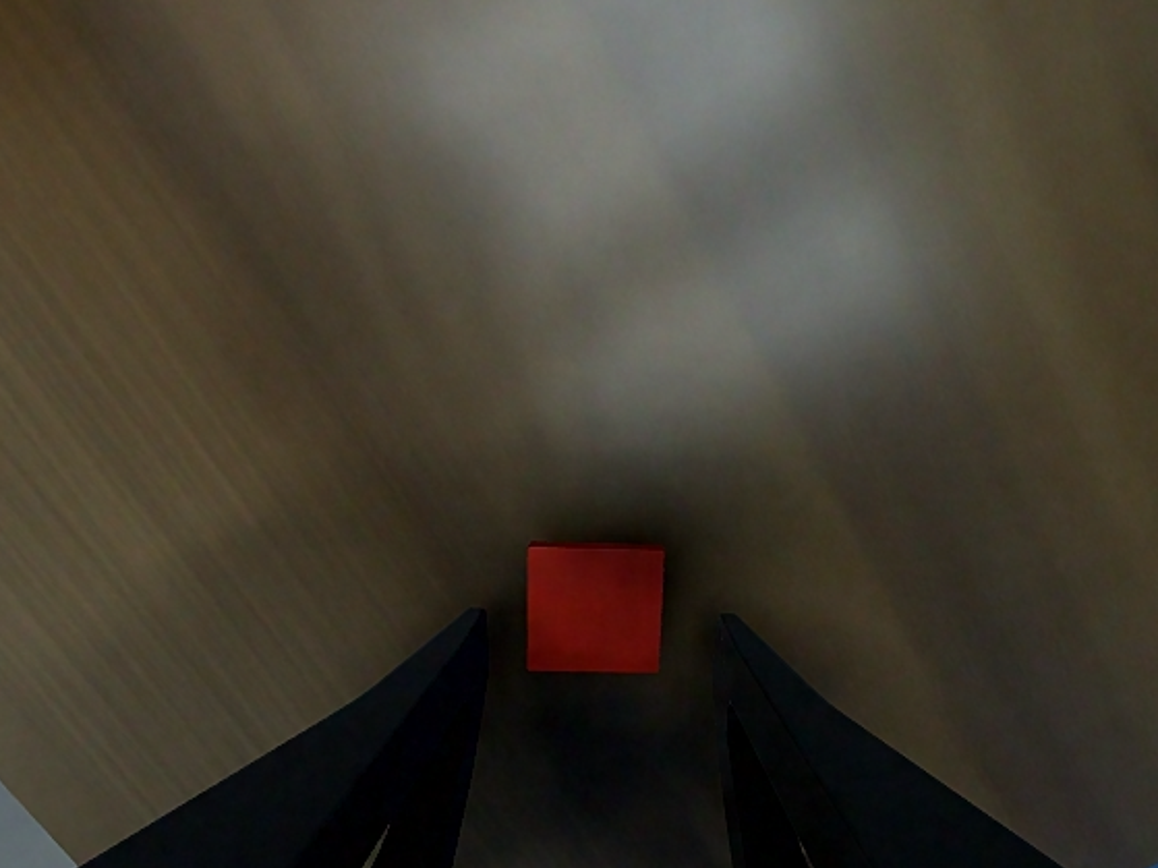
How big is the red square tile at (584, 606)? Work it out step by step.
Physical size ≈ 2.6 cm
Endpoints: (528, 605), (662, 608)
Size in the image = √((662 - 528)² + (608 - 605)²) = 134 px
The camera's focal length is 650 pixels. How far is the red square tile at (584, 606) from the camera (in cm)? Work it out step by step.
Depth = focal length × physical size / size in the image = 650 × 2.6 / 134 = 12.6 cm
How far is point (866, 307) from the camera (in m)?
0.117
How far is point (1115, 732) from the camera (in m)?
0.137
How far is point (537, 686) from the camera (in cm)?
13.1
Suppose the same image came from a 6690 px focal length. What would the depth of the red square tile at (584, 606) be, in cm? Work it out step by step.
Depth = focal length × physical size / size in the image = 6690 × 2.6 / 134 = 129.8 cm
